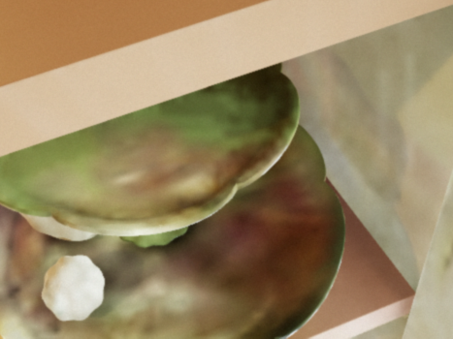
Q1. Could you tell me the width of the white scalloped ornament at (72, 296)?
A1. It's about 4.4 centimeters across.

